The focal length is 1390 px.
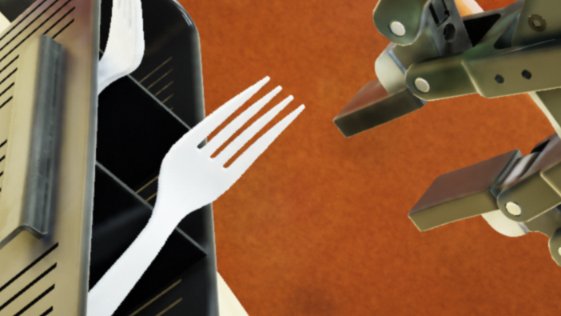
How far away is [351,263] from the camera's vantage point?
4.867 ft

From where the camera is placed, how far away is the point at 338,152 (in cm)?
144.2

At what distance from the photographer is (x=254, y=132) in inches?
18.36

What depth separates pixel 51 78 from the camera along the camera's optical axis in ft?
1.69

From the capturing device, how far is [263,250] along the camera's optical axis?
1496mm

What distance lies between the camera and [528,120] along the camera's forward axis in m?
1.40

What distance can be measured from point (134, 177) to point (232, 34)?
0.88m

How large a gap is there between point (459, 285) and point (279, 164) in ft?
0.75

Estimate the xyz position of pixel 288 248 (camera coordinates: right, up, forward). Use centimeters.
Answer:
(0.8, -9.7, 149.0)

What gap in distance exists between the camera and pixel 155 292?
1.611 ft

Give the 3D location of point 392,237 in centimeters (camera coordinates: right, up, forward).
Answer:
(11.8, -8.3, 146.5)

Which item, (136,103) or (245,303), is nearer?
(136,103)

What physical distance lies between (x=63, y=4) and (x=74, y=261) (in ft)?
0.58

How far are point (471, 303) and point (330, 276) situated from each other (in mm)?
152

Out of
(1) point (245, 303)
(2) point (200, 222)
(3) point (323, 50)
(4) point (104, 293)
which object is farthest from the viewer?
(1) point (245, 303)

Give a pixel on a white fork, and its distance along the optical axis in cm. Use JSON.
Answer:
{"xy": [193, 174], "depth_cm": 47.2}

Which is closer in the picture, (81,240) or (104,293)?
(81,240)

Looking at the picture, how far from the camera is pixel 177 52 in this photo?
1.986 feet
